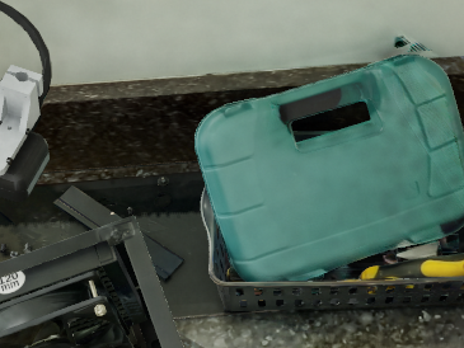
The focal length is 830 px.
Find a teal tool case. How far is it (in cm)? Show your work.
Pixel: (343, 191)
Opposite edges: (313, 82), (363, 258)
Size in the image = sqrt((363 - 313)**2 + (258 - 82)**2) = 183 px
Real size ~ 16.5 cm
Depth = focal length * real size / size in the image = 830 * 16.5 / 183 = 74.8 cm
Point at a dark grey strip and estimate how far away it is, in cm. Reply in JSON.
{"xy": [89, 219], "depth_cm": 84.6}
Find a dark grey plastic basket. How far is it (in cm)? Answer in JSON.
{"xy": [346, 300], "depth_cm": 77.9}
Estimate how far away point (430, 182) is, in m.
0.759
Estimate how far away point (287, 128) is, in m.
0.740
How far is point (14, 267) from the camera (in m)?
0.604
